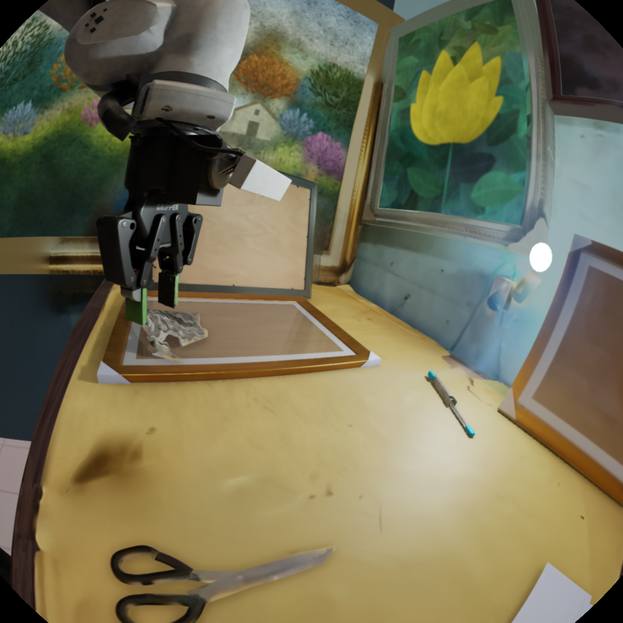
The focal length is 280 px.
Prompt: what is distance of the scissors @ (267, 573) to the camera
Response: Roughly 143 mm.

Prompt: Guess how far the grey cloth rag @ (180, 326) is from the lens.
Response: Roughly 448 mm.

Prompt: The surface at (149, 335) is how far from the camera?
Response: Roughly 383 mm.

